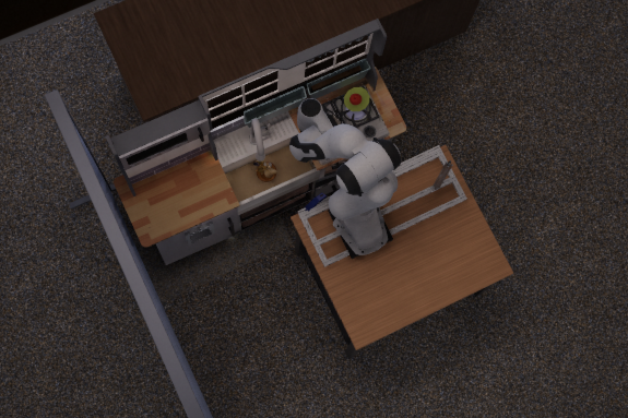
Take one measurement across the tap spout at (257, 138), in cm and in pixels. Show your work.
Real size: about 16.0 cm
Edges: (254, 119), (261, 161)
Size in pixels = sqrt((261 - 254)^2 + (161 - 119)^2) = 43 px
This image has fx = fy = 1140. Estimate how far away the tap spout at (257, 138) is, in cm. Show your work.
Depth = focal length * real size / size in pixels = 1140 * 16.0 / 43 = 424.2 cm
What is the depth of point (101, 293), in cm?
472.1
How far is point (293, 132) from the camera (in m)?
4.357
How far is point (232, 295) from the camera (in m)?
4.743
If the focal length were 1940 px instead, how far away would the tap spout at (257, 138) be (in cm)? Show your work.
Depth = focal length * real size / size in pixels = 1940 * 16.0 / 43 = 721.9 cm
